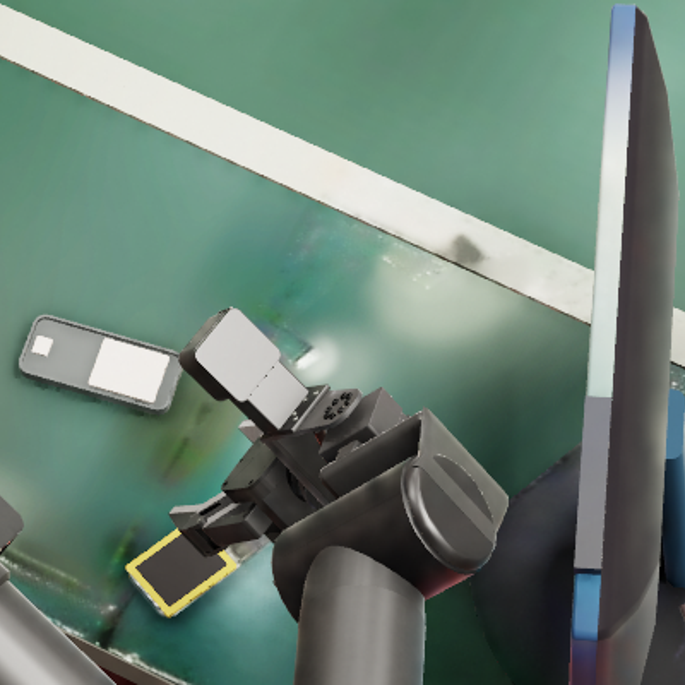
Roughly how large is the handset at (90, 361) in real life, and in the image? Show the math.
Real size ~ 11.4 cm
Edge pixels: (25, 343), (176, 386)
Size in the image = sqrt((176 - 25)**2 + (386 - 343)**2) = 157 px
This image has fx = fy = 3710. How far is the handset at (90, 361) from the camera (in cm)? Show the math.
Depth = focal length * real size / size in the image = 3710 * 11.4 / 157 = 269.4 cm
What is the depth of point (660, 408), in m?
2.382
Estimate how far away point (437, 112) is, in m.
2.821
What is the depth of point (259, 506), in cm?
235.8
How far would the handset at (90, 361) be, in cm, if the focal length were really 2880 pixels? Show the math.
Depth = focal length * real size / size in the image = 2880 * 11.4 / 157 = 209.1 cm
